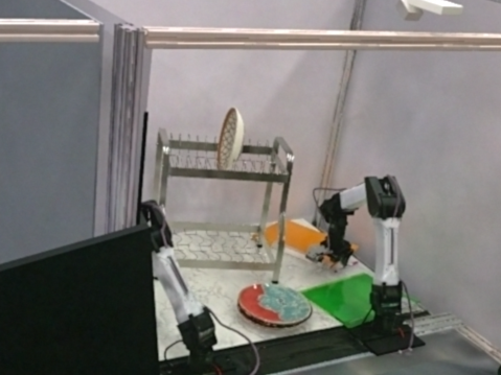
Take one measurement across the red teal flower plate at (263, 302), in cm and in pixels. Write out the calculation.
Actual size ~ 21.7 cm
Edges: (239, 303), (309, 303)
Size in pixels = 309 - 239 = 70 px
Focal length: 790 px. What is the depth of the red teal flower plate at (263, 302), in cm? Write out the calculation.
Depth = focal length * actual size / size in pixels = 790 * 21.7 / 70 = 244.9 cm
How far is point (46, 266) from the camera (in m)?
1.086
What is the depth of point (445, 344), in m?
2.354
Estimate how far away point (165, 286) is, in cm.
202.3
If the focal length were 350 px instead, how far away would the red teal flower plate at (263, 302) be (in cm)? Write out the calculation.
Depth = focal length * actual size / size in pixels = 350 * 21.7 / 70 = 108.5 cm
